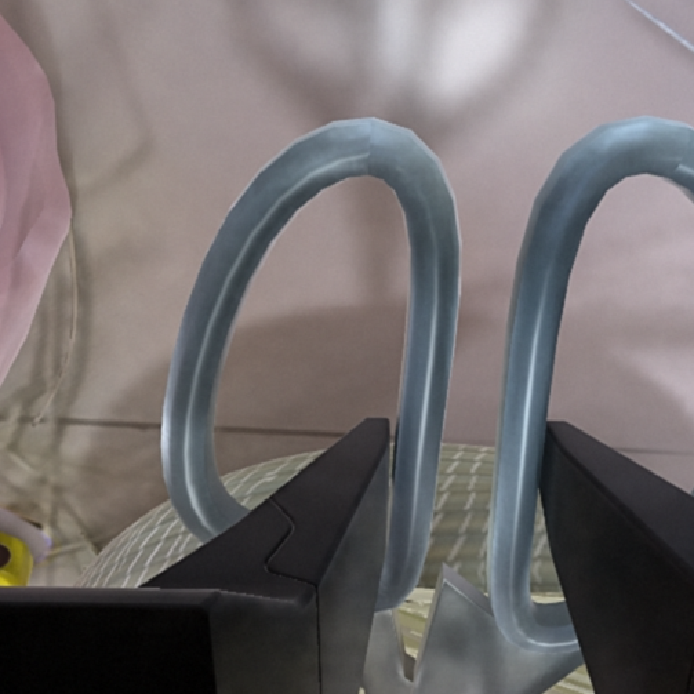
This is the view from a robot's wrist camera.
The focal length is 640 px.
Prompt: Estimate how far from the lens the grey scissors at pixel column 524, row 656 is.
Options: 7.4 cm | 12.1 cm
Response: 12.1 cm

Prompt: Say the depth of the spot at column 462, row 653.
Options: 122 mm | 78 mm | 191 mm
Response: 122 mm

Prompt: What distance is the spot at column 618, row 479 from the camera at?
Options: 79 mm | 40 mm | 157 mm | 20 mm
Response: 79 mm

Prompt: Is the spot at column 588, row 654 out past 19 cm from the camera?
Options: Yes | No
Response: No

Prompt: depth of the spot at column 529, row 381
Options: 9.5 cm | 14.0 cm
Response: 9.5 cm

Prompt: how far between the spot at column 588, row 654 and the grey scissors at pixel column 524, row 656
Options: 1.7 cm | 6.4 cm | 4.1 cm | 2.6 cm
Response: 4.1 cm

